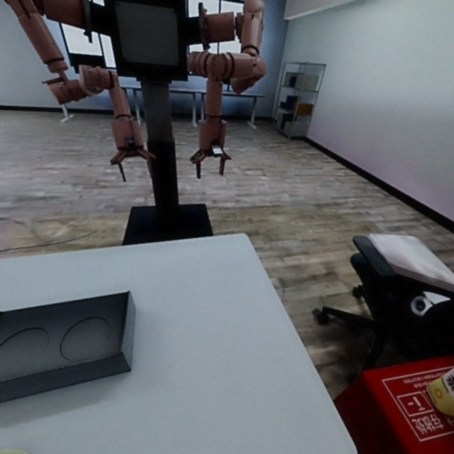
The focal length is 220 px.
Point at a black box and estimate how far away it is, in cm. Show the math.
Position in the image: (50, 336)
Edges: (59, 302), (72, 385)
Apparent size = sqrt((72 - 59)^2 + (385 - 302)^2) = 84 px
Real size: about 16.0 cm
Distance = focal length * real size / apparent size = 220 * 16.0 / 84 = 41.9 cm
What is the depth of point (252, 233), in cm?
204.7
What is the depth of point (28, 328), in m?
0.414
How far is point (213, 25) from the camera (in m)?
0.884
